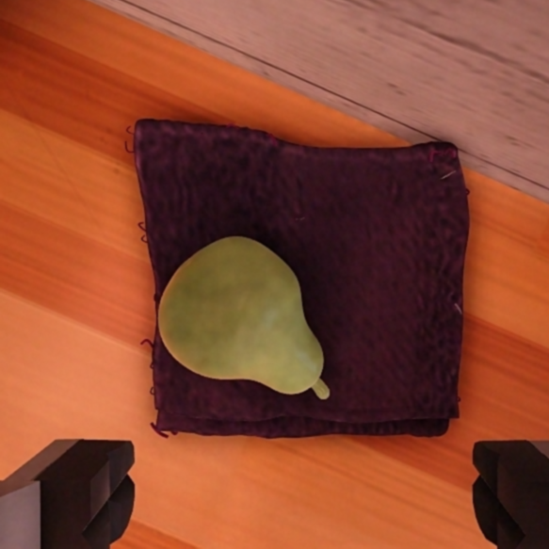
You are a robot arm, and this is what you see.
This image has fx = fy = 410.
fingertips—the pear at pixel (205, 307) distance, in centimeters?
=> about 4.1 centimeters
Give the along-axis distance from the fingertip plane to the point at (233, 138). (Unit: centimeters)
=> about 4.7 centimeters
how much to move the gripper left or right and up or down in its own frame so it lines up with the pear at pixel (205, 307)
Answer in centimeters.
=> 2.3 centimeters left and 3.3 centimeters up
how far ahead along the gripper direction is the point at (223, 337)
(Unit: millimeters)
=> about 8 millimeters
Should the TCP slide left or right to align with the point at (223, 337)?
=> left
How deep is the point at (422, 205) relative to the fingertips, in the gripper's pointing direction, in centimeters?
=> about 4.9 centimeters
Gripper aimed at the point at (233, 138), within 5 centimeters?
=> no
